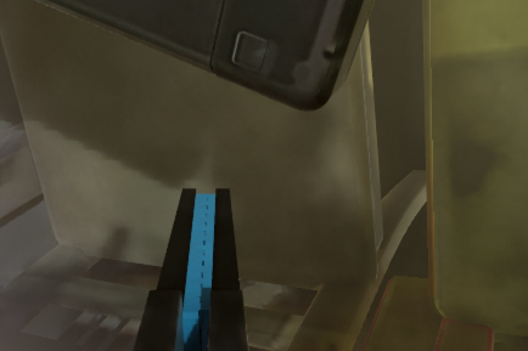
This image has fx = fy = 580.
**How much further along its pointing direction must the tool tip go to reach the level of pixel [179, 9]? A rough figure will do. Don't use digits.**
Three inches

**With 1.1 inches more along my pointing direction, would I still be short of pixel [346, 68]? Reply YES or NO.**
YES

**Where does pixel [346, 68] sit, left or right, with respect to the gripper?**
Right

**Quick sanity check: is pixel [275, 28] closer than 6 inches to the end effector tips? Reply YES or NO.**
YES

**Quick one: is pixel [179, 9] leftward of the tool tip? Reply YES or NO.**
YES

